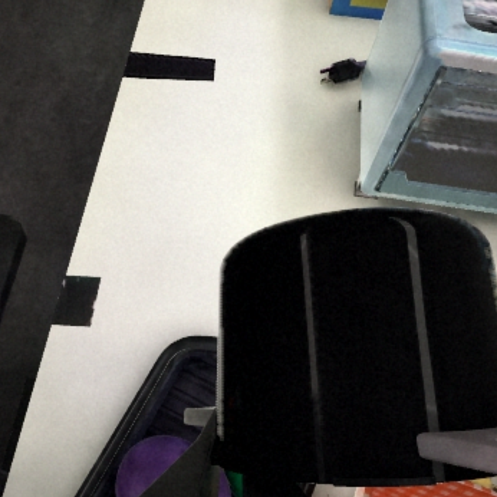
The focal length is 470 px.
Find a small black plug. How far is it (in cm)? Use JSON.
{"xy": [348, 73], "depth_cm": 59.6}
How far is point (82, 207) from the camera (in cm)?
140.4
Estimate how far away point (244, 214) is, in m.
0.499
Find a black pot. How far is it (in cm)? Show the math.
Position in the image: (351, 367)
Endpoints: (388, 206), (388, 486)
Apparent span = 486 − 206 = 280 px
Real span ≈ 8.0 cm
Depth = focal length × real span ÷ apparent span = 470 × 8.0 ÷ 280 = 13.4 cm
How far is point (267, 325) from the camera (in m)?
0.150
